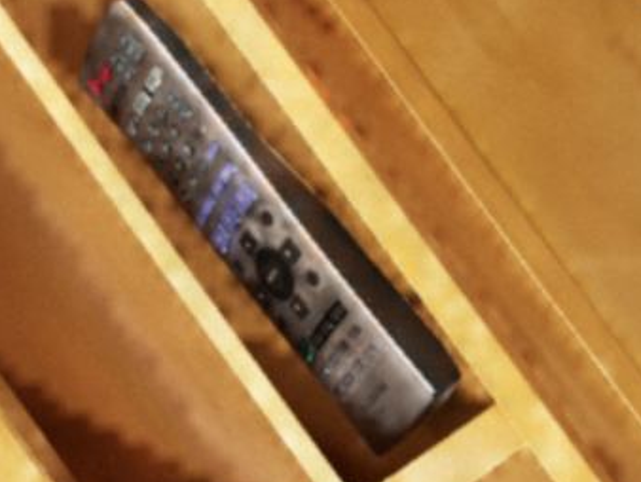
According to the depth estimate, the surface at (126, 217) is 58.6 centimeters from the camera.
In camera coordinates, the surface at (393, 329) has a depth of 61.7 centimeters.
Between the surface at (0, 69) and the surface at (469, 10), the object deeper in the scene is the surface at (469, 10).
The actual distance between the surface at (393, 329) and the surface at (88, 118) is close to 18.4 centimeters.
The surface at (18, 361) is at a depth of 68.1 centimeters.
